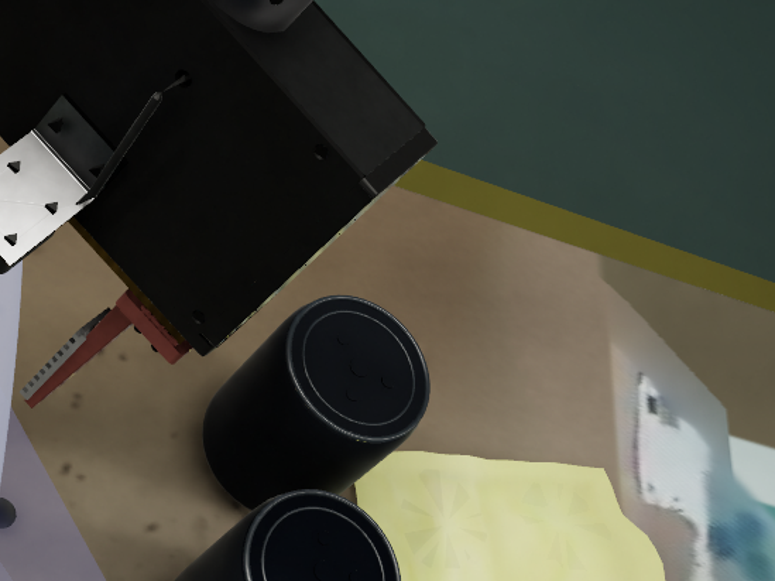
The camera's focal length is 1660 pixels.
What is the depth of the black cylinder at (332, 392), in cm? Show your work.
Real span ≈ 10.4 cm
Endpoints: (230, 495), (402, 323)
Apparent span = sqrt((402 - 230)^2 + (495 - 323)^2) = 243 px
Distance from the camera = focal length * real span / apparent span = 1660 * 10.4 / 243 = 71.0 cm
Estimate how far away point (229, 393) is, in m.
0.698
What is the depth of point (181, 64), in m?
0.457
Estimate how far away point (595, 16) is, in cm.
223.5
